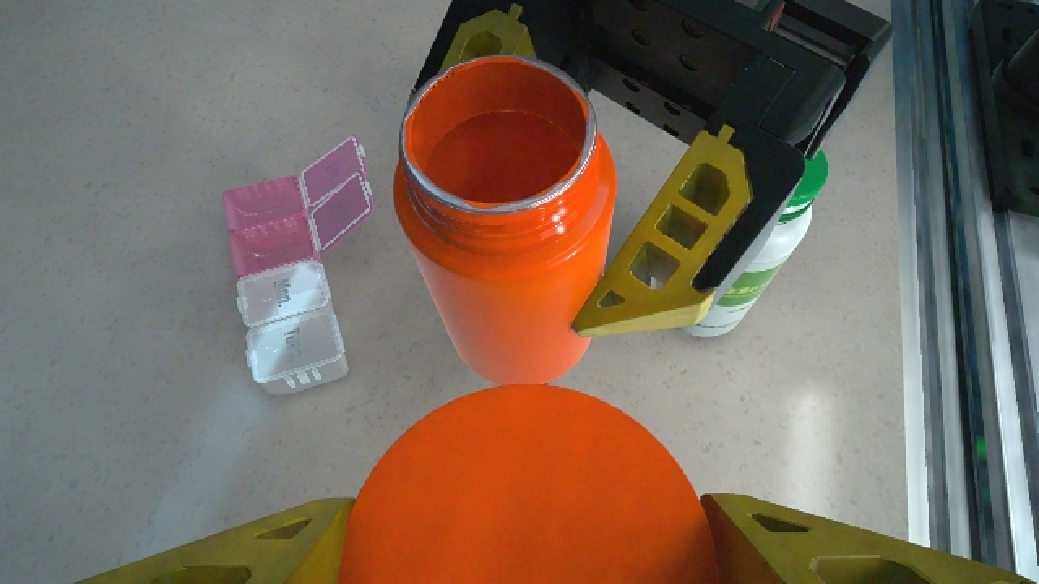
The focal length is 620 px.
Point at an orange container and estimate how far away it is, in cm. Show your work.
Position in the image: (533, 260)
Edge pixels: (394, 205), (610, 233)
Apparent size = √((610 - 394)² + (233 - 205)²) = 218 px
Actual size ≈ 4.9 cm
Distance = focal length × actual size / apparent size = 620 × 4.9 / 218 = 13.9 cm
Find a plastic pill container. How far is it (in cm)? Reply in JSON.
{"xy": [268, 304], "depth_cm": 28.6}
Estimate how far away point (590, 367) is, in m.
0.304
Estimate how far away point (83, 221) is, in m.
0.334
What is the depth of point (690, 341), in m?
0.314
